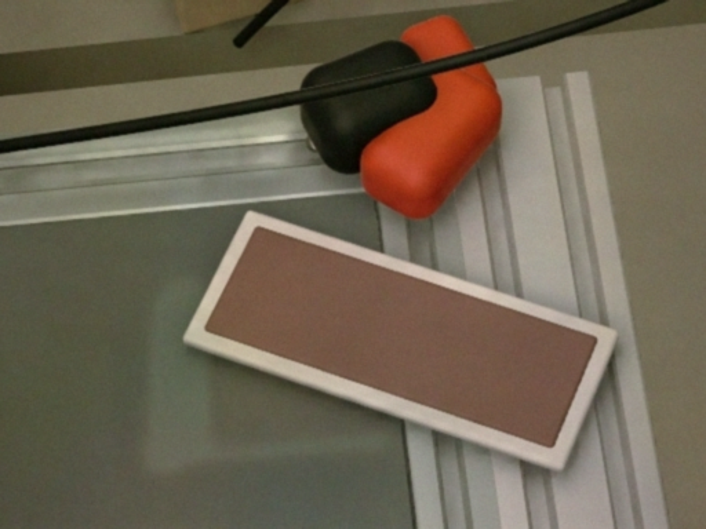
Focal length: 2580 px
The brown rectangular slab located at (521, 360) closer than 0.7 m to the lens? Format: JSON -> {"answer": false}
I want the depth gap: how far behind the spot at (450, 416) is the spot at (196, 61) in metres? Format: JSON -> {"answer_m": 0.165}
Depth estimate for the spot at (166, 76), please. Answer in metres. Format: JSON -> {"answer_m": 1.104}
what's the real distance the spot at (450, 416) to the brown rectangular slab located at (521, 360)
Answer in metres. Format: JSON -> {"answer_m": 0.035}
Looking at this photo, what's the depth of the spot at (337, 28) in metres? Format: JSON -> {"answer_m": 1.087}
